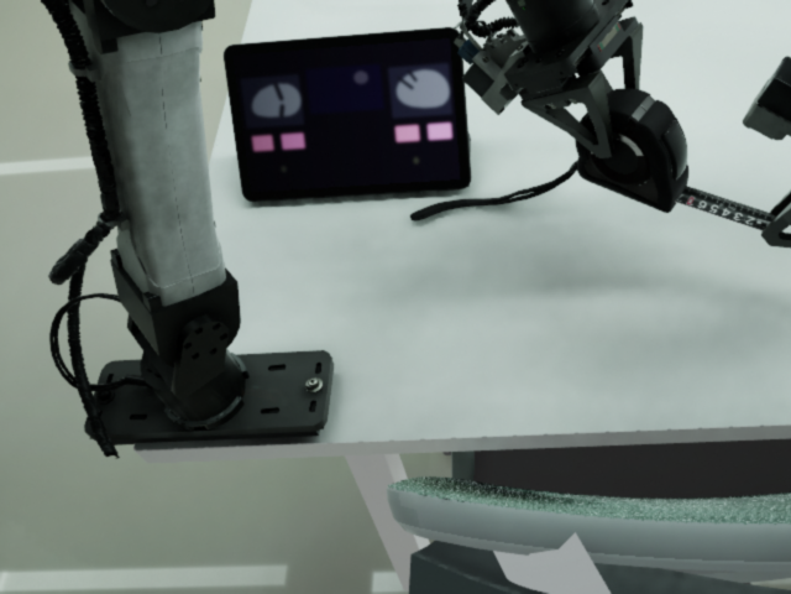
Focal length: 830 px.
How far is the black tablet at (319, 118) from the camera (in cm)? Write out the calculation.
Actual size: about 22.8 cm
Edges: (232, 126), (465, 107)
Size in pixels = sqrt((465 - 232)^2 + (126 - 107)^2) = 234 px
Depth = focal length * actual size / size in pixels = 830 * 22.8 / 234 = 80.9 cm
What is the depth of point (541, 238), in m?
0.77
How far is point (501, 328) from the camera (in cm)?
71.3
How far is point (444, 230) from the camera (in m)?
0.78
